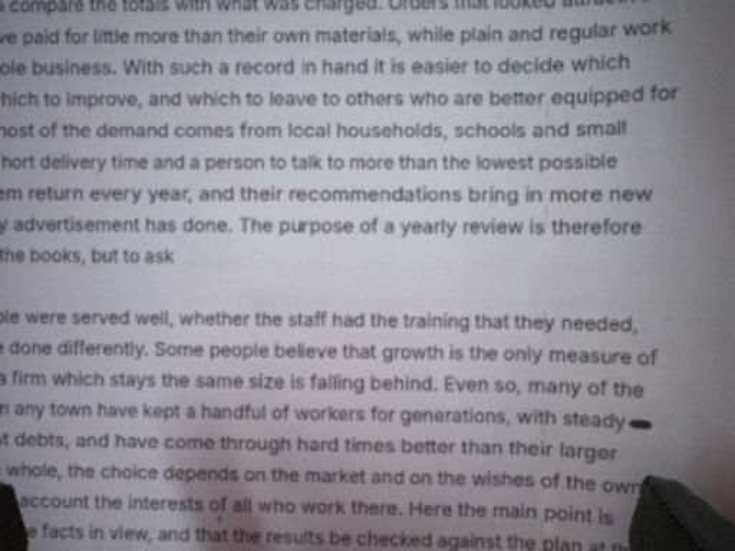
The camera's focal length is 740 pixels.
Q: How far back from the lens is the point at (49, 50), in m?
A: 0.131 meters.
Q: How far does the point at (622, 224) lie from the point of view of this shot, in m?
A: 0.125 meters.
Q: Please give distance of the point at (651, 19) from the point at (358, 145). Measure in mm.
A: 53 millimeters.
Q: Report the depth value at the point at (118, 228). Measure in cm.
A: 13.1 centimeters.
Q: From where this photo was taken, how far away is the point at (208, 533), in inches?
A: 5.2 inches.
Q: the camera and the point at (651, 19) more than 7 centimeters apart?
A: Yes.
